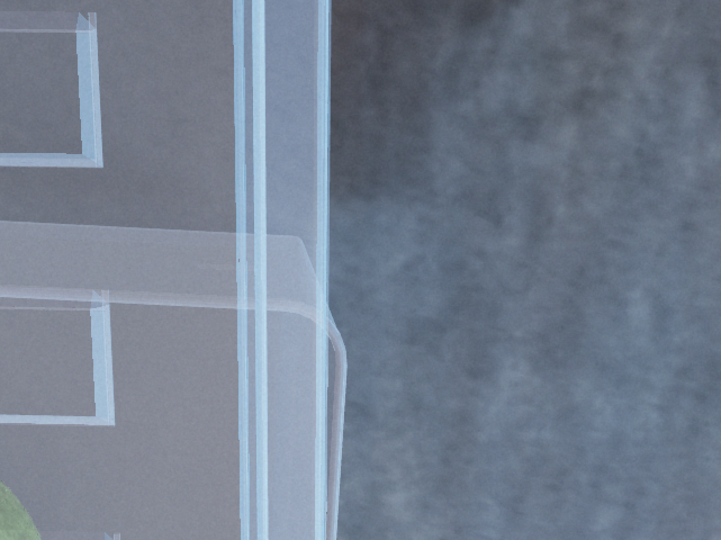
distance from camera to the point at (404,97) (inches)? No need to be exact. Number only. 10
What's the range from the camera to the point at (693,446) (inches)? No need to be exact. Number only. 11
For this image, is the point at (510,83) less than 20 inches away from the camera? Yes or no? Yes
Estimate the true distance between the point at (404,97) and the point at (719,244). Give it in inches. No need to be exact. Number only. 3
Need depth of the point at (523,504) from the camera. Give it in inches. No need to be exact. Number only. 11
